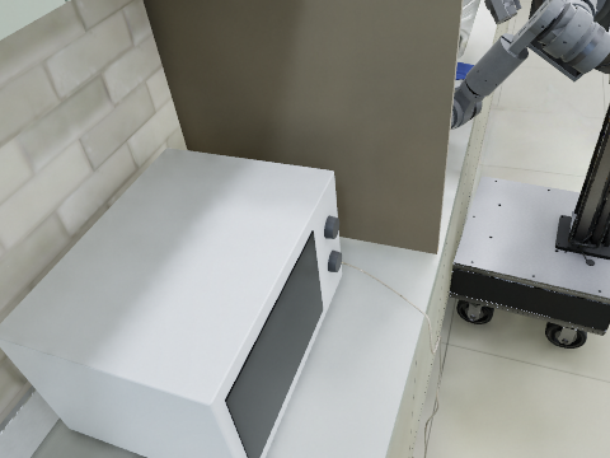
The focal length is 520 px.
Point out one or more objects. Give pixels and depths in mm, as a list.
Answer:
- microwave oven (228, 281): 769 mm

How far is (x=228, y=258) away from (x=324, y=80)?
0.388 metres

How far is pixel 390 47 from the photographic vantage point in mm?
876

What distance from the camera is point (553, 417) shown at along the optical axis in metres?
1.786

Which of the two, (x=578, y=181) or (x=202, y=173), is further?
(x=578, y=181)

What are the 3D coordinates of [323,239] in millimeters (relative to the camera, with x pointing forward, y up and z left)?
(947, -19, -33)

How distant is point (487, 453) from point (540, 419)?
0.766ft

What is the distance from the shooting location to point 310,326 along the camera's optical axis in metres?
0.954

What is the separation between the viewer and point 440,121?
93.4 centimetres

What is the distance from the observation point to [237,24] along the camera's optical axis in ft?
3.119

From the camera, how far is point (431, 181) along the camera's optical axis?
1028 mm

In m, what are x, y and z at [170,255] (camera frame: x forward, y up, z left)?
(0.823, -0.041, 0.211)

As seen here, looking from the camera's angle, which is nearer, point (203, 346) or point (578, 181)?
point (203, 346)

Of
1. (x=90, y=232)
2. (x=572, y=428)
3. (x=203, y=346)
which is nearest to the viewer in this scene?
(x=203, y=346)

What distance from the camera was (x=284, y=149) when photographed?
1.110m

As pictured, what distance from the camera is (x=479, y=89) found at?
3.913 ft

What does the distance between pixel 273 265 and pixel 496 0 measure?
1.403 meters

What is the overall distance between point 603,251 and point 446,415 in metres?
0.771
